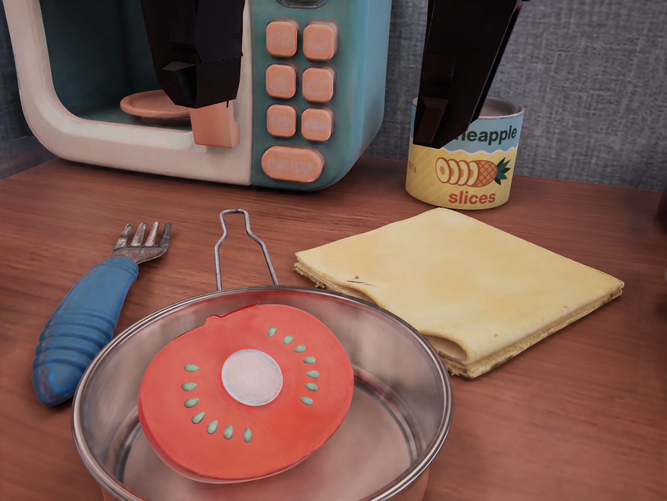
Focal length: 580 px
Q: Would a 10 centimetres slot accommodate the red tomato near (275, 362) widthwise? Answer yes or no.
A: yes
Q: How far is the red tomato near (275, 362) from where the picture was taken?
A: 15.8 centimetres
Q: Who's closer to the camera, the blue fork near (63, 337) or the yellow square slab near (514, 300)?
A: the blue fork
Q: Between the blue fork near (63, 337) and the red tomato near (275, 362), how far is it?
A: 8.1 centimetres
